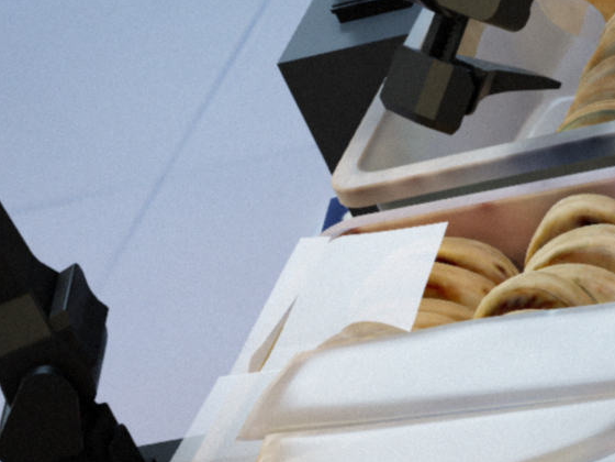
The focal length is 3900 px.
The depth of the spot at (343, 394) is 2.19 m.
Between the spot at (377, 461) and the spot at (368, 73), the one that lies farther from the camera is the spot at (368, 73).
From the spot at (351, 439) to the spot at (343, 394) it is 0.05 m.
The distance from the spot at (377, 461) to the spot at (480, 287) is 0.24 m.
